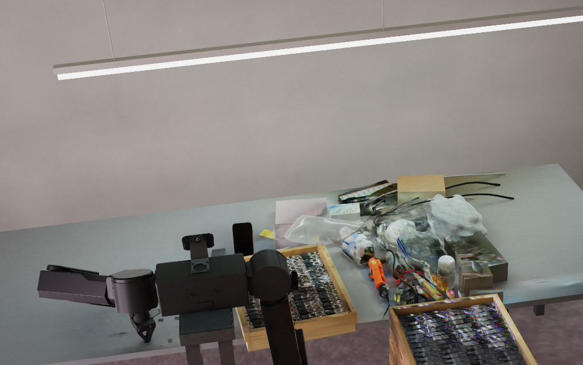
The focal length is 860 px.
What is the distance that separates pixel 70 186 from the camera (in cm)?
457.1

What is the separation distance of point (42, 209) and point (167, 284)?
239.7 cm

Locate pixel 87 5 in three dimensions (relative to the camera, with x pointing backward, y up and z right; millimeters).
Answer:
(-4150, 857, -989)

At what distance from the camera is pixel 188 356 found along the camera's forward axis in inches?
96.45

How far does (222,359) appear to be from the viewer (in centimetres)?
246.9

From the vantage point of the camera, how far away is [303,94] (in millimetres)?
4491

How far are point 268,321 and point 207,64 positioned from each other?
209.4 centimetres

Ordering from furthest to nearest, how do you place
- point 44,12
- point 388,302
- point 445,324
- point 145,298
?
point 44,12
point 388,302
point 445,324
point 145,298

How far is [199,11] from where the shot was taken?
422.7 cm

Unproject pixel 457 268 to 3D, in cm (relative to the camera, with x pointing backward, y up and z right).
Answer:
(-325.4, -32.6, 62.8)

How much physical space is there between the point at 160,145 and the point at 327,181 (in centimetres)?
93.6

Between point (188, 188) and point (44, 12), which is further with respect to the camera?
point (188, 188)

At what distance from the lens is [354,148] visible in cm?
466.7

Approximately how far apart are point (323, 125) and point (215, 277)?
2.25 metres

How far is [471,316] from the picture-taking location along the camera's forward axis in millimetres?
2942

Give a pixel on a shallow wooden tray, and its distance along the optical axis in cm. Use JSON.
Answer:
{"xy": [348, 305], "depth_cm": 297.7}

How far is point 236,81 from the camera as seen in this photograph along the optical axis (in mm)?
4413

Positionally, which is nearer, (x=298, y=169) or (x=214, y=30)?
(x=214, y=30)
